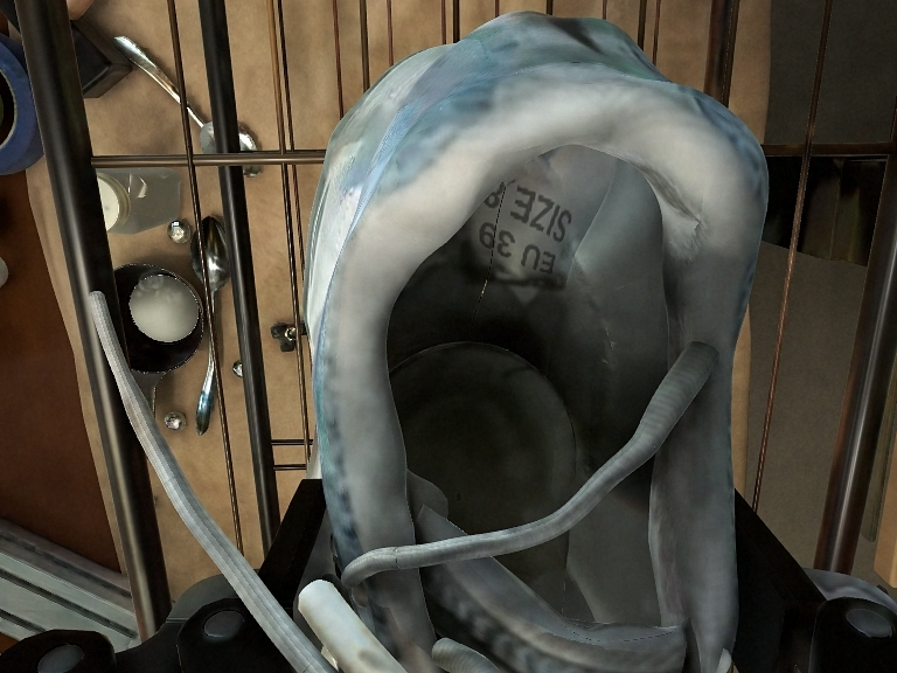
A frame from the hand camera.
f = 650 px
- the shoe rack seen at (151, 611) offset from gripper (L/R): Left by 13 cm.
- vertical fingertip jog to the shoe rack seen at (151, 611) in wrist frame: Down by 11 cm.
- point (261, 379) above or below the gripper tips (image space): Above.
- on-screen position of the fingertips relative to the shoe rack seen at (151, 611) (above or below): Above.
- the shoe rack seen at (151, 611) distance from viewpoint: 26 cm.
